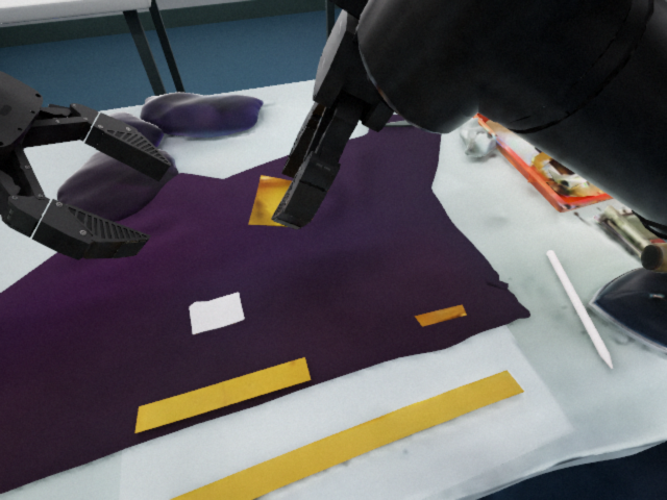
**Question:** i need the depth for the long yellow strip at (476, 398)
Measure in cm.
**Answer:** About 37.0 centimetres

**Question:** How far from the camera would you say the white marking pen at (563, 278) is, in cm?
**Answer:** About 45.8 centimetres

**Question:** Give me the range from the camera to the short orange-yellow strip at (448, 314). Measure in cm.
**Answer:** About 43.3 centimetres

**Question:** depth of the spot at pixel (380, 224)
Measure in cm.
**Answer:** About 52.6 centimetres

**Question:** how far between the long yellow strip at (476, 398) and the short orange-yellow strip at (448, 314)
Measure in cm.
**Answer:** About 9.6 centimetres

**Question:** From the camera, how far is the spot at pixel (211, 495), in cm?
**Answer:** About 32.3 centimetres

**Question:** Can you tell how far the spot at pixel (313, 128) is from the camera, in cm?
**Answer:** About 36.7 centimetres

